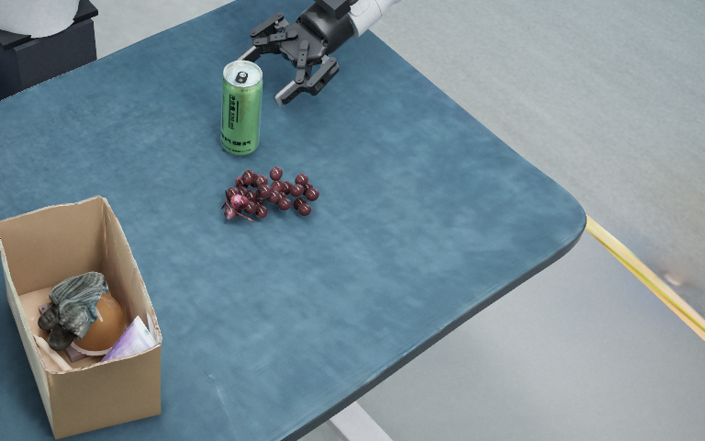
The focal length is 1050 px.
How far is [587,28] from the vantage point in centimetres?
308.8

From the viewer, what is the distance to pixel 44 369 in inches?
44.79

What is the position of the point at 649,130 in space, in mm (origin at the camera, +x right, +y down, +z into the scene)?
(799, -241, 2833)

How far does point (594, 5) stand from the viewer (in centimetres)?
316.3

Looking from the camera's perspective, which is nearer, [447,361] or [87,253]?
[87,253]

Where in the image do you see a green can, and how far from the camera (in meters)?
(240,115), 1.517 meters

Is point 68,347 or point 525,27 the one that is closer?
point 68,347

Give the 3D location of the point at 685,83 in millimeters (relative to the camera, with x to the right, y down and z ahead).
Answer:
(941, -388, 2979)

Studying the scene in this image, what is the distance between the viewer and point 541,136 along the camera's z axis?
2773mm

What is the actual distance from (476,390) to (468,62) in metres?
1.057

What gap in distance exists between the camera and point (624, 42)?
10.058ft

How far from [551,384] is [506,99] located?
0.890m

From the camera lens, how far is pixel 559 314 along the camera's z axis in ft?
7.877

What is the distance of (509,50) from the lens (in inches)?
117.46

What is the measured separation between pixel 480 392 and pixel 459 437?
4.81 inches

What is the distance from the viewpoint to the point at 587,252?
99.66 inches

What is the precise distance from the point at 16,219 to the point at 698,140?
2066 millimetres

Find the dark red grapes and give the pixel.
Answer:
(237, 204)

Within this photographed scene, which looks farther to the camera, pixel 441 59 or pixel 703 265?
pixel 441 59
